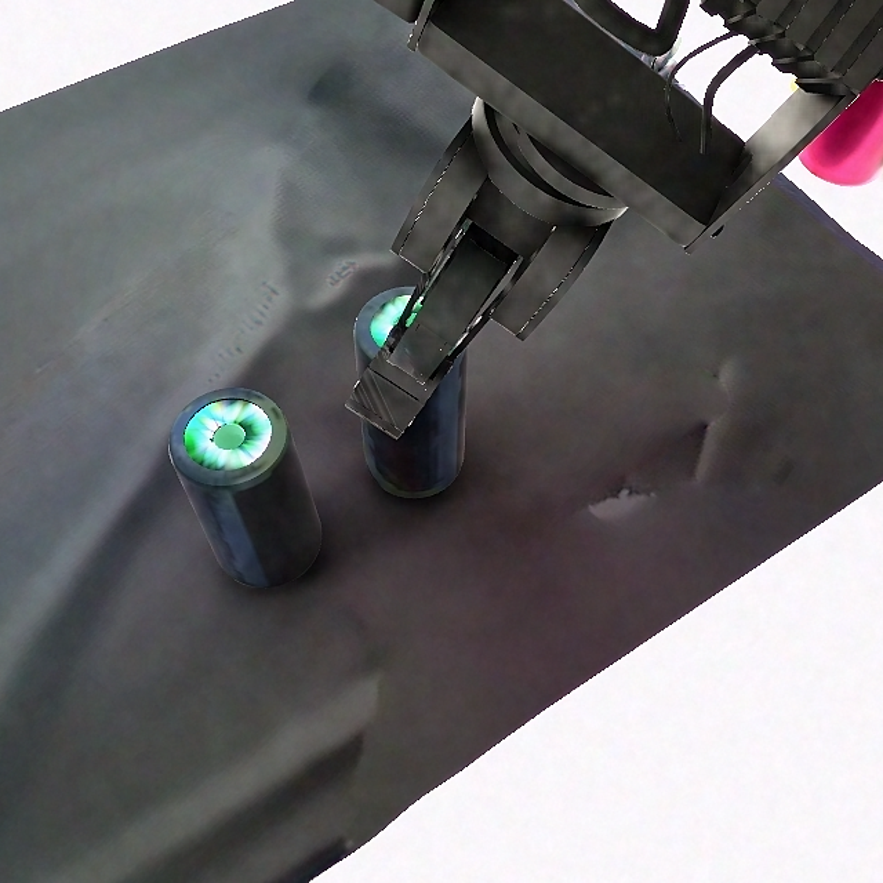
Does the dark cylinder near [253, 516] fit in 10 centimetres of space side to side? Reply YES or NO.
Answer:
YES
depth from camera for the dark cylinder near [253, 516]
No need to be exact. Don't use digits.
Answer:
thirty-seven centimetres
